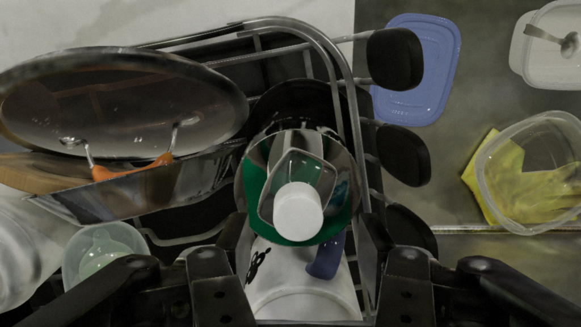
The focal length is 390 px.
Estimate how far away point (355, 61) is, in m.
0.569
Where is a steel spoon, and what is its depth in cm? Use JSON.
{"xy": [567, 47], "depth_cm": 53.1}
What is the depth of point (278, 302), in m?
0.240
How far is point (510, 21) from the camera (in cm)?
55.3
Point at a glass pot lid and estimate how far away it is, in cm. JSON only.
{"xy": [117, 103], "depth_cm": 20.8}
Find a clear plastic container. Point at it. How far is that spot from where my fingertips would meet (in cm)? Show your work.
Where the fingertips would meet: pixel (302, 236), depth ≈ 16.4 cm
Clear plastic container: pixel (535, 148), depth ≈ 60.6 cm
Ahead = object depth - fingertip depth = 60.6 - 16.4 = 44.2 cm
Right of the fingertips ≈ 37.7 cm
Down from the fingertips ≈ -5.4 cm
Total distance = √(ahead² + right² + down²) = √(44.2² + 37.7² + (-5.4)²) = 58.3 cm
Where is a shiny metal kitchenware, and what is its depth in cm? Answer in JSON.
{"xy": [85, 201], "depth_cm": 20.2}
